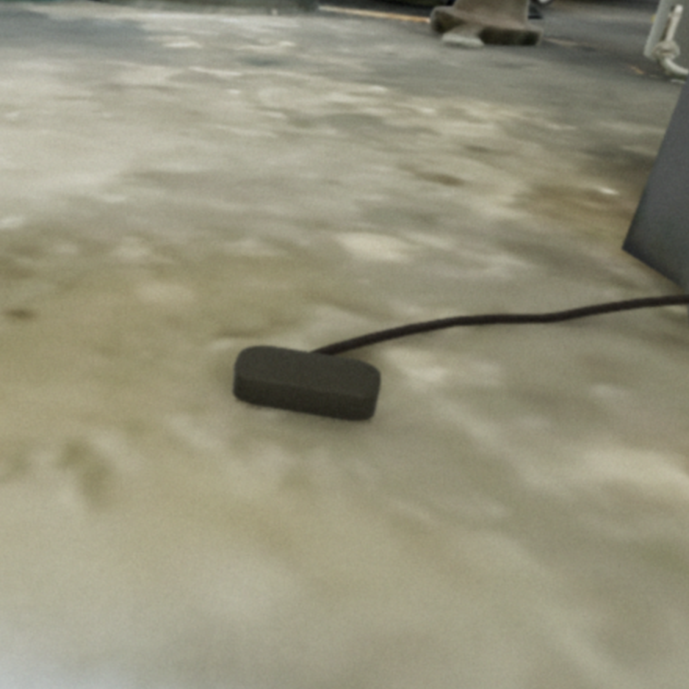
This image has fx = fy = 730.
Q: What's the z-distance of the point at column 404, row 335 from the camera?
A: 9.1 inches
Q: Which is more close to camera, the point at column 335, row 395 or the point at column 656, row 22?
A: the point at column 335, row 395
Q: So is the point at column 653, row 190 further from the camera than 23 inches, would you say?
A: no
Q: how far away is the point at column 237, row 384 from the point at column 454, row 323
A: 3.3 inches
